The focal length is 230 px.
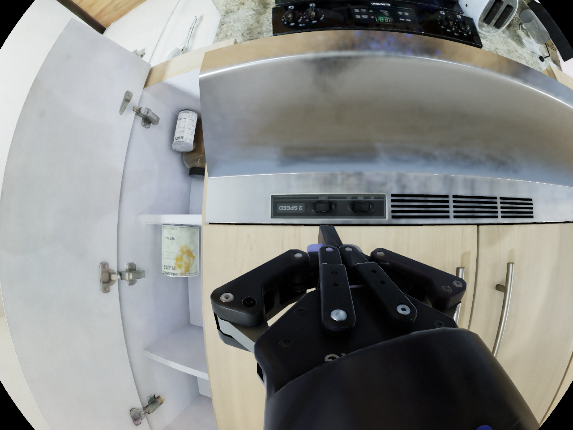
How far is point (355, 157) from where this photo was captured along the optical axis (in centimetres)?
24.8

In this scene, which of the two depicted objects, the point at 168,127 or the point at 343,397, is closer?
the point at 343,397

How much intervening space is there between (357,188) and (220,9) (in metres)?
1.050

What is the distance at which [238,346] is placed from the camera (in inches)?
3.50

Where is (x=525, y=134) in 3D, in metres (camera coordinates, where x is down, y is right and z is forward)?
(-0.094, 0.279, 0.148)

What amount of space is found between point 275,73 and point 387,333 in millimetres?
191

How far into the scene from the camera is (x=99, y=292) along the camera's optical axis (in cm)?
31.4

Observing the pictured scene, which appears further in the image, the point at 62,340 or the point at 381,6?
the point at 381,6

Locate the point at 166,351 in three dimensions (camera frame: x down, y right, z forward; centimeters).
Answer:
(32.1, -28.2, 41.8)

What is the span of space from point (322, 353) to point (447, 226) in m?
0.261

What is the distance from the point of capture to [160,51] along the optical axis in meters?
0.808

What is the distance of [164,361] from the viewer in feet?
1.263

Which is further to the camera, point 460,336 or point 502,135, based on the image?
point 502,135

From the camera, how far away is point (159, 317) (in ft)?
1.575

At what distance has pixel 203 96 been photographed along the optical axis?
0.188 meters

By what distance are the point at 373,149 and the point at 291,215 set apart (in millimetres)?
126

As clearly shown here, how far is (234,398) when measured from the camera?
274 mm
